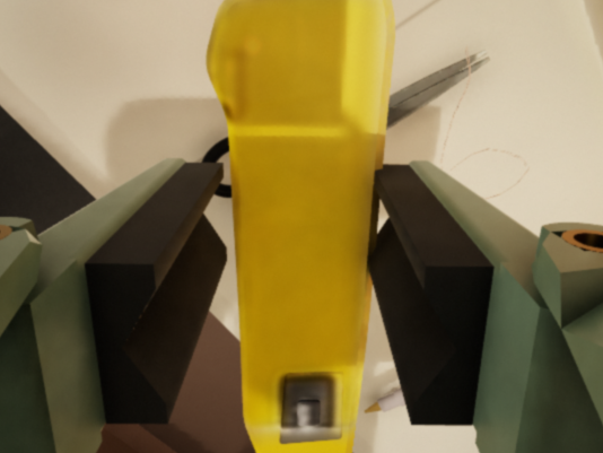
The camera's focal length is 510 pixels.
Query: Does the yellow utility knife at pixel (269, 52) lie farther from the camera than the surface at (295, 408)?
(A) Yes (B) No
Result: (B)
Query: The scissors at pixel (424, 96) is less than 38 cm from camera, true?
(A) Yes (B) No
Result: (A)
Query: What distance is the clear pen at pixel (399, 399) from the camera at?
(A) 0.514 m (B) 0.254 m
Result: (B)
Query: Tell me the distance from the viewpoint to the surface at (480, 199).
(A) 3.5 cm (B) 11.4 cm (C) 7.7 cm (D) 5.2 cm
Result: (C)
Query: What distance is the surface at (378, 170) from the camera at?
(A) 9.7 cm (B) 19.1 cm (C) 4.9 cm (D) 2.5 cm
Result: (A)
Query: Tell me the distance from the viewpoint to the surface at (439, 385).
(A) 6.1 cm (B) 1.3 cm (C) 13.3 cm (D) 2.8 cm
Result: (A)
